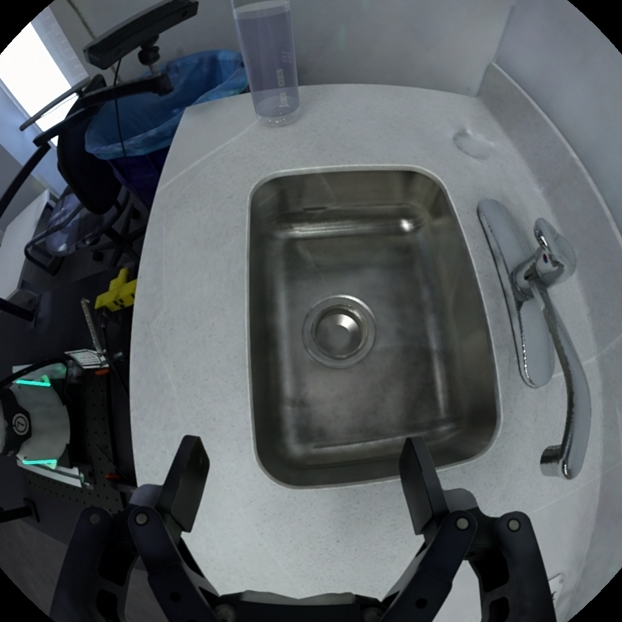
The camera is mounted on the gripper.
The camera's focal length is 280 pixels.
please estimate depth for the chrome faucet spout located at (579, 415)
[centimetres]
10.7 cm
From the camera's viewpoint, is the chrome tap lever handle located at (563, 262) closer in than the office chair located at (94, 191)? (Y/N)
Y
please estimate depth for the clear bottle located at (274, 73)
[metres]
0.273 m
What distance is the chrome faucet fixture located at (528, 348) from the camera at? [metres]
0.244 m
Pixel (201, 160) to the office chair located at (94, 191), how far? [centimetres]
62.8 cm
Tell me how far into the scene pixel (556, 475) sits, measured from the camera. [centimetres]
10.3 cm
